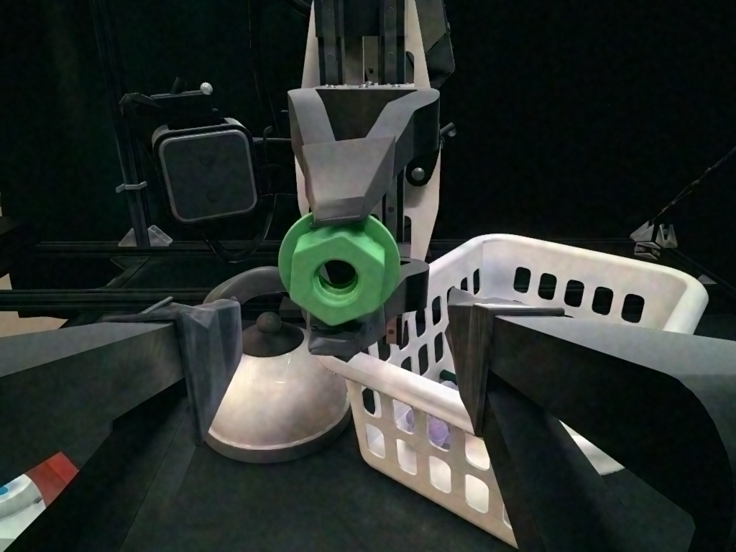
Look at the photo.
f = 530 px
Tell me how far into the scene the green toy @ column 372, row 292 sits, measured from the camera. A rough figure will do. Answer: Roughly 14 centimetres from the viewpoint.
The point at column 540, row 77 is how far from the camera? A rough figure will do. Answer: About 69 centimetres from the camera.
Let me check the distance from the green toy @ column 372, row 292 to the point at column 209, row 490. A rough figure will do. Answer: Roughly 29 centimetres.
